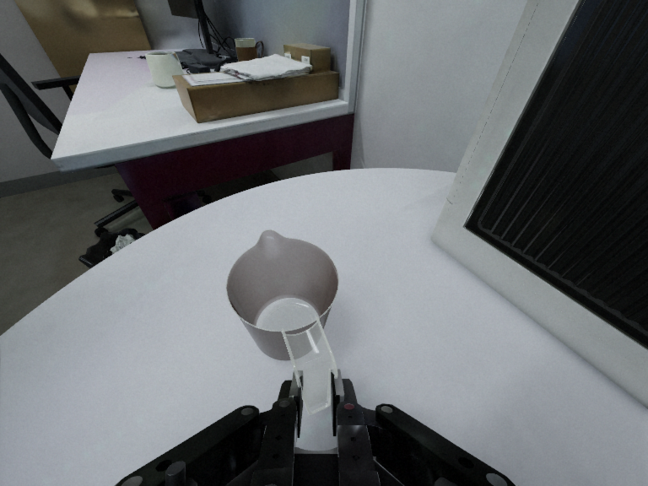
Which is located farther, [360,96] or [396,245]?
[360,96]

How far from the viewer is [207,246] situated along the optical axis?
1.091ft

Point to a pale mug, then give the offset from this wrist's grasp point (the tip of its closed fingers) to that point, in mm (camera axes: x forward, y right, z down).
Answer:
[170, 62], offset (690, -520, -714)

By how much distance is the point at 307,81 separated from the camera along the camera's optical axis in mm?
740

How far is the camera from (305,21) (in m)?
0.834

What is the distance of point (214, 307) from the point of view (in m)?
0.266

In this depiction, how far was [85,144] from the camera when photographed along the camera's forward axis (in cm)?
54.6

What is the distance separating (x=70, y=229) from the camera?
1.482 metres

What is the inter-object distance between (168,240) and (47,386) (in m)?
0.181

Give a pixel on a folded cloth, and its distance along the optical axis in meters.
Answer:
(279, 68), 0.695 meters

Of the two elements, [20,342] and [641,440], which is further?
[20,342]

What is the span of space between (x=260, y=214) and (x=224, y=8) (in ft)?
5.305

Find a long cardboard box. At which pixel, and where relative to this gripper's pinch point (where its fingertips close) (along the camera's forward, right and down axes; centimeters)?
[246,95], offset (50.2, -20.3, -48.8)

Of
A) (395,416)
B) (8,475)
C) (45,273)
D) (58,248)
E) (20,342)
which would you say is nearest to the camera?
(395,416)

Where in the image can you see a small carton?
[318, 63]

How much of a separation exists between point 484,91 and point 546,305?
0.464 m

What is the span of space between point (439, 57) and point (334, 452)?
0.719m

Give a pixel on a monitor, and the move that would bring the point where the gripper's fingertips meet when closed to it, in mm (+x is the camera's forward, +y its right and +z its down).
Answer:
(178, 7), offset (1080, -720, -1268)

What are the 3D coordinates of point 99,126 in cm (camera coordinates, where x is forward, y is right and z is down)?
(62.8, -56.0, -29.2)

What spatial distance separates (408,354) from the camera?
232 millimetres

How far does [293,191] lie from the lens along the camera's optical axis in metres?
0.433

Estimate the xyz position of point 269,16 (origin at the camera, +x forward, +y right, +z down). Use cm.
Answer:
(100.5, -21.8, -90.6)
